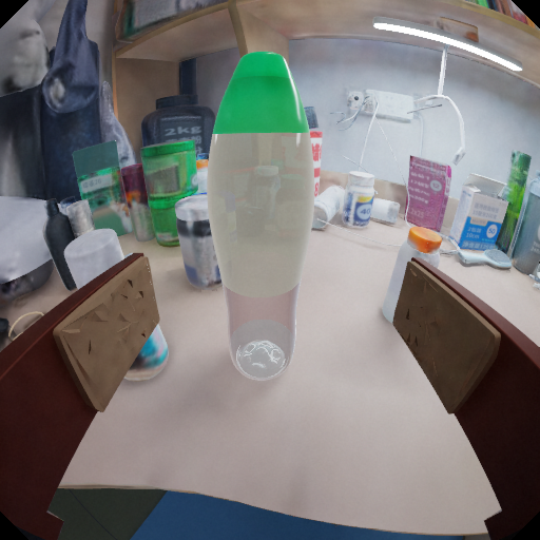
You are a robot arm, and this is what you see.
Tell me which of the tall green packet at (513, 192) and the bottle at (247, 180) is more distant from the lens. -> The tall green packet is the farther one.
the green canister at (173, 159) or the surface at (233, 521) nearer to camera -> The green canister at (173, 159), by the look of it.
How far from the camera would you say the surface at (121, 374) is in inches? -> 1.9 in or so.
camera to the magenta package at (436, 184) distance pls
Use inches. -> 16.5 in, roughly.
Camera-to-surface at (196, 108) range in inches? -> About 18.9 in.
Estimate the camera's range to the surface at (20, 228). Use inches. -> Depth: 10.2 in.
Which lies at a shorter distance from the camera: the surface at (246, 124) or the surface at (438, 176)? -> The surface at (246, 124), by the look of it.
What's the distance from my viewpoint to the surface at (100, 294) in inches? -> 1.7 in, roughly.
